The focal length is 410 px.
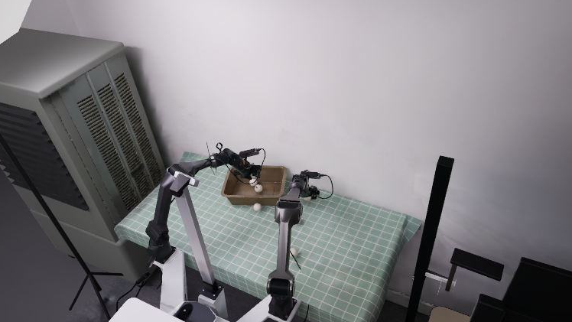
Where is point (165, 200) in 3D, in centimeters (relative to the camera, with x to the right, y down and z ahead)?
(-48.6, 15.7, 163.5)

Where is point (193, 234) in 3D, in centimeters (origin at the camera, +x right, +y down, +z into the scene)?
(-32.1, 25.4, 139.9)

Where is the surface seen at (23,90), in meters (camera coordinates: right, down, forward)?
(-1.056, -0.283, 1.631)

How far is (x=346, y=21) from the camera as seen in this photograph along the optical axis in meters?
1.457

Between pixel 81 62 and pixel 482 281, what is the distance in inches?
81.99

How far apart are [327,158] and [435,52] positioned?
2.342 ft

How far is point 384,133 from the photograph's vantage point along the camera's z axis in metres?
1.673

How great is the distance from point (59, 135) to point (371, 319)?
1490mm

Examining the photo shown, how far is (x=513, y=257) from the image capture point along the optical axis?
68.79 inches

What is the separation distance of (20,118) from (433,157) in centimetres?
175.6

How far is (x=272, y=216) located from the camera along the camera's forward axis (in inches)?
76.35

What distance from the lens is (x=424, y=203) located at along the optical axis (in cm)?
179.8

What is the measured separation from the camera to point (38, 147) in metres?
1.834

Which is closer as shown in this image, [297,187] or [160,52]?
[297,187]

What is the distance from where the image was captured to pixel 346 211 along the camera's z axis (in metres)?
1.927

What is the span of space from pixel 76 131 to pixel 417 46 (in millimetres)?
1474

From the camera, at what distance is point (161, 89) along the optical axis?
217.7 cm

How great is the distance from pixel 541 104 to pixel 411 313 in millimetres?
982

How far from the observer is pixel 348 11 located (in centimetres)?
143.2

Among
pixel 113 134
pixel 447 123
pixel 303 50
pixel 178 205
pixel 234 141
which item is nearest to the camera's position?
pixel 178 205

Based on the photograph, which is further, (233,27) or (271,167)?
(271,167)

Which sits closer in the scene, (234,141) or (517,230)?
(517,230)

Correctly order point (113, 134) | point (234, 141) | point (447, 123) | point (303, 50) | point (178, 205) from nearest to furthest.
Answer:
point (178, 205) → point (447, 123) → point (303, 50) → point (113, 134) → point (234, 141)
